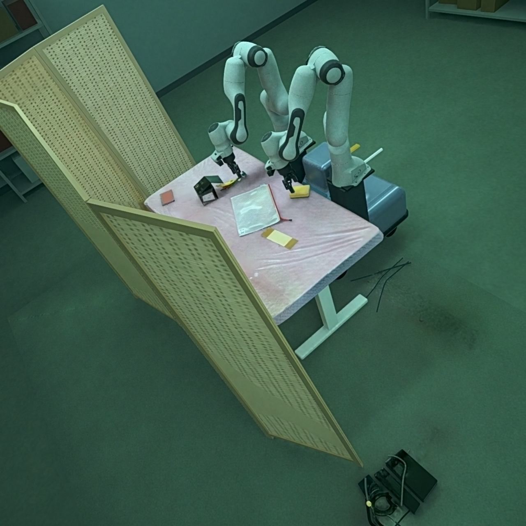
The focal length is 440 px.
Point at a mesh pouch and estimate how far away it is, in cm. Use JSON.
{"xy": [256, 200], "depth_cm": 250.7}
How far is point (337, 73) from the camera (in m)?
1.856
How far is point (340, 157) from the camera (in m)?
2.248
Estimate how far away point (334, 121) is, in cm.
207.5
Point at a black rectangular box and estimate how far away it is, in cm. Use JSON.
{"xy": [390, 483], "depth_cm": 201.4}
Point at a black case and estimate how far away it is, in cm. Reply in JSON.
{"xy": [422, 479], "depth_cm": 197.4}
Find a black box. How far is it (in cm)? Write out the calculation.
Pixel: (203, 192)
Edge pixels: (203, 176), (216, 199)
Size in pixels = sqrt((216 - 203)^2 + (199 - 176)^2) = 26 px
True size ≈ 15.4 cm
Distance = focal length * true size / size in pixels = 440 * 15.4 / 26 = 260.6 cm
